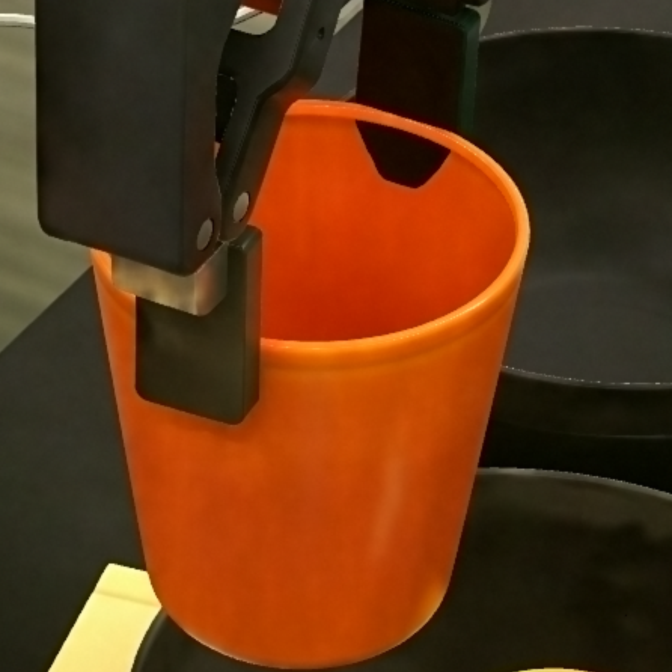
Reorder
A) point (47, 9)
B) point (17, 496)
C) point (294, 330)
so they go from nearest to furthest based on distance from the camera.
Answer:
point (47, 9), point (294, 330), point (17, 496)

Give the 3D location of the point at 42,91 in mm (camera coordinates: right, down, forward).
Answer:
(-45, -37, 550)

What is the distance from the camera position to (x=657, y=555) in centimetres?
79.6

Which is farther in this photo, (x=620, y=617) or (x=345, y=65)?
(x=345, y=65)

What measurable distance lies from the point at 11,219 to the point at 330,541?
1.743 meters

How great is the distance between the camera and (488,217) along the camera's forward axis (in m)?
0.655

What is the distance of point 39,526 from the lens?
37.06 inches

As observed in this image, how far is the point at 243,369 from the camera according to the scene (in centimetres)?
59.8

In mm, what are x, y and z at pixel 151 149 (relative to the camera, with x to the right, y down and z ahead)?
(-28, -28, 546)

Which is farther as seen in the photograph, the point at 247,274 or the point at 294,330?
the point at 294,330

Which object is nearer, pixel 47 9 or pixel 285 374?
pixel 47 9

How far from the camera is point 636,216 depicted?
3.299ft

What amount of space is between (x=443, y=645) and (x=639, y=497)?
0.184 feet

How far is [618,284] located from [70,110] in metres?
0.463

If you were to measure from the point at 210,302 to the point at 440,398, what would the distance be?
0.181ft

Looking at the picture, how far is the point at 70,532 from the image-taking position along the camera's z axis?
0.939 m

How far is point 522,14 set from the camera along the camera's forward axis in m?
1.159

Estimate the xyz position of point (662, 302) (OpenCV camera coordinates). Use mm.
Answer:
(89, -9, 991)

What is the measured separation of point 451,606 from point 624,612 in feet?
0.126

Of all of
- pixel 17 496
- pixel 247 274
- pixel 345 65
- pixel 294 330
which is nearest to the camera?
pixel 247 274

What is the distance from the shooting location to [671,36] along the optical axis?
0.993m

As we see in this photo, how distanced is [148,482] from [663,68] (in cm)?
38.7

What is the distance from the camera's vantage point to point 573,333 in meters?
0.979
